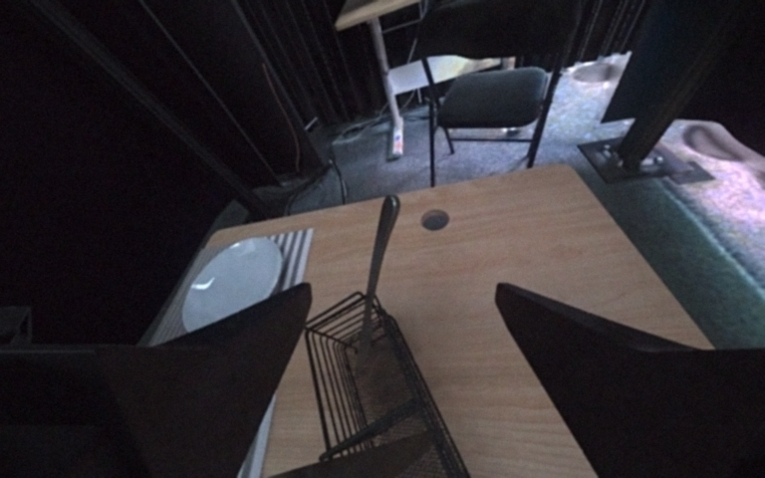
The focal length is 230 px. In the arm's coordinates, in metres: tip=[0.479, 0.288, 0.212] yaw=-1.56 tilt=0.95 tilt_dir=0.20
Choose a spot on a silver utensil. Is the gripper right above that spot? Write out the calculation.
Silver utensil: pixel (392, 210)
Spot straight below the gripper: (437, 361)
Gap right in the picture ≈ -0.007 m
Gap up in the picture ≈ 0.069 m
Picture right, in the arm's axes = (cos(yaw), sin(yaw)) = (cos(-1.56), sin(-1.56)) = (0.011, -1.000)
Picture up, in the arm's axes = (-sin(yaw), cos(yaw)) = (1.000, 0.011)
Move = gap right × picture right + gap up × picture up = -0.007 × (0.011, -1.000) + 0.069 × (1.000, 0.011) = (0.069, 0.008) m
Goal = tip + move = (0.479, 0.288) + (0.069, 0.008) = (0.548, 0.296) m
Distance to move = √(0.069² + 0.008²) = 0.069 m
Lined up (within 0.02 m)? 0.069 ≥ 0.02, so no
